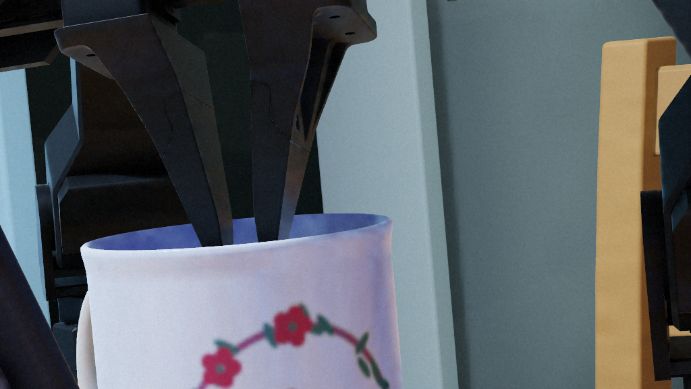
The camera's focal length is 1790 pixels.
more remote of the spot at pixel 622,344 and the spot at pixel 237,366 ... the spot at pixel 622,344
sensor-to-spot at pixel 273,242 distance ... 46.7 cm
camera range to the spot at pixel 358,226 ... 53.2 cm
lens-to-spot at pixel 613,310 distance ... 119.8 cm
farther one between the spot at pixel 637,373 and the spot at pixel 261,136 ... the spot at pixel 637,373
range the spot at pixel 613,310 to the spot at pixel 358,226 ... 69.2 cm
